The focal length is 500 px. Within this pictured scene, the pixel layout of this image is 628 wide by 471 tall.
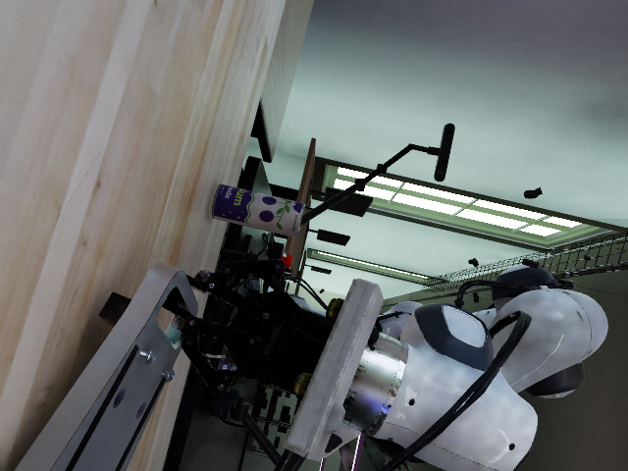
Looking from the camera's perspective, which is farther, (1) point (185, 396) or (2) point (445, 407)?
(1) point (185, 396)

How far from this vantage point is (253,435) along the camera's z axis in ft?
3.59

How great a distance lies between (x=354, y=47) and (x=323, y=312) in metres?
1.42

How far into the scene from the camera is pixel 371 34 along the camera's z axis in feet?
6.57

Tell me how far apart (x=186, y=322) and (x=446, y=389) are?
231 millimetres

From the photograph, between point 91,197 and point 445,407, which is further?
point 445,407

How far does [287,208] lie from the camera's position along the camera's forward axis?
0.72 m

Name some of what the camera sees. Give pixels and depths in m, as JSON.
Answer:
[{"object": "can", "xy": [287, 215], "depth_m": 0.715}]

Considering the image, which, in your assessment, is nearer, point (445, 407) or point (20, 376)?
point (20, 376)

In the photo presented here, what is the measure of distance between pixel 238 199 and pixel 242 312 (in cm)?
29.7

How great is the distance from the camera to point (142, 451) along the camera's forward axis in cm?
67.4

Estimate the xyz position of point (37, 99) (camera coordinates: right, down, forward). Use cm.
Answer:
(-15.2, -7.5, 27.4)

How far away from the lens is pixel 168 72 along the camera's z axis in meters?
0.45

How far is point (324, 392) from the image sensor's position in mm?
348

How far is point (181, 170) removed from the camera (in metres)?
0.56

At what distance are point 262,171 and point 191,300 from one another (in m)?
0.57

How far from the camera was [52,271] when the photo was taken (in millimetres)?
331

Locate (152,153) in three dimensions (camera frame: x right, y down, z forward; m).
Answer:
(-0.149, -0.076, 0.460)
